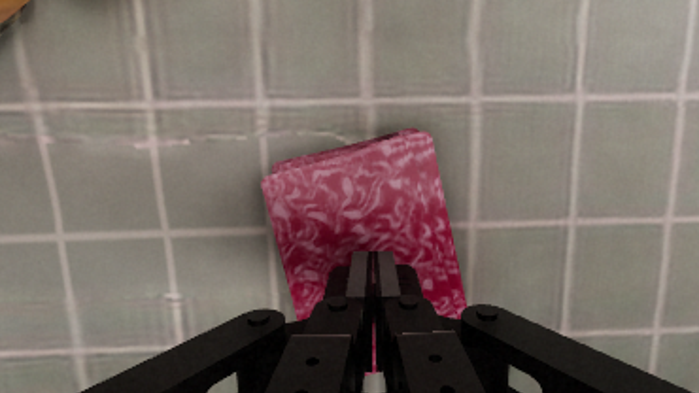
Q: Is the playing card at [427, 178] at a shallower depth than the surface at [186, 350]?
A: no
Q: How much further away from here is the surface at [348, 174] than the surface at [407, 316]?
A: How much farther the surface at [348, 174] is than the surface at [407, 316] from the camera: 5.4 cm.
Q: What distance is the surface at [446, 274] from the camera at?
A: The camera is separated from the surface at [446, 274] by 17.0 cm.
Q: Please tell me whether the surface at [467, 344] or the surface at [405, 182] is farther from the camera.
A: Comparing the surface at [405, 182] and the surface at [467, 344], the more distant object is the surface at [405, 182].
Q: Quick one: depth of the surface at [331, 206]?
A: The camera is separated from the surface at [331, 206] by 16.6 cm.
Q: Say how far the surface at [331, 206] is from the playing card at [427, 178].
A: distance from the surface at [331, 206] to the playing card at [427, 178] is roughly 3.6 cm
